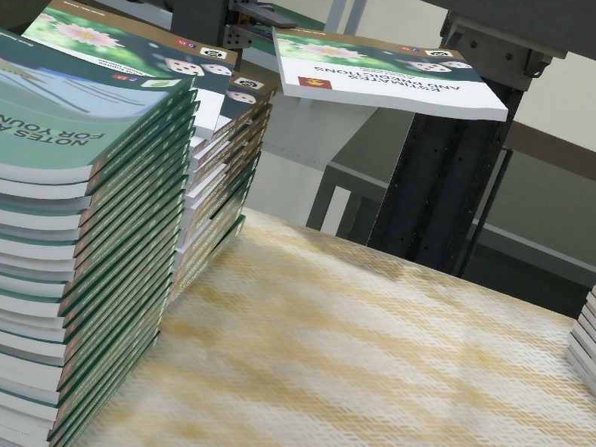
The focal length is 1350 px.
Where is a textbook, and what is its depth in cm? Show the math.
Position in the image: (451, 76)
Endpoints: (276, 59), (489, 88)
Size in the image = sqrt((489 - 276)^2 + (88 - 59)^2) = 215 px
Physical size ≈ 21.3 cm
Distance = focal length * physical size / size in the image = 1350 * 21.3 / 215 = 133.7 cm
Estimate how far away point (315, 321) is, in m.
1.386
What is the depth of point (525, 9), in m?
1.699
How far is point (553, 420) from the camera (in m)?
1.346
